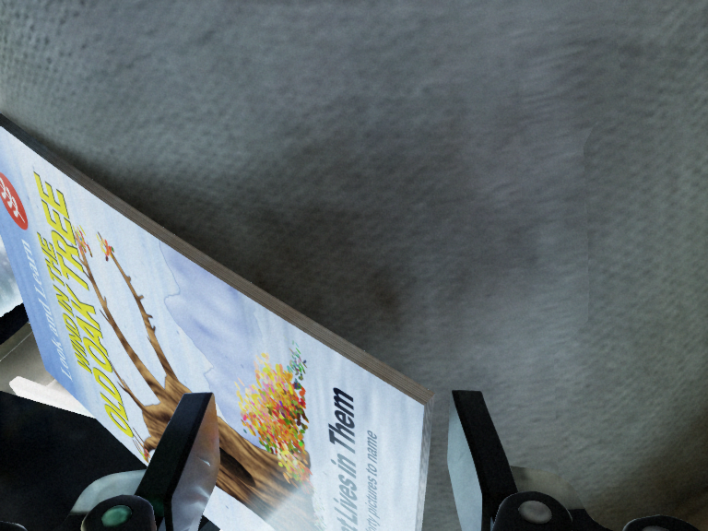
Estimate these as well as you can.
If I'm looking through this camera, how far away is the spot at (589, 487)? A rough figure will do.
Answer:
20 cm.
Estimate the real-world distance between the spot at (132, 61) and the spot at (589, 487). A rough figure will do.
Answer:
19 cm.
the depth at the spot at (132, 61)? A rough figure will do.
Answer:
16 cm.
How much distance lies between the spot at (441, 286) and the spot at (646, 74), point to point? A rough figure will do.
Answer:
7 cm.
Camera distance of the spot at (335, 512)? A rough figure will do.
Answer:
18 cm.
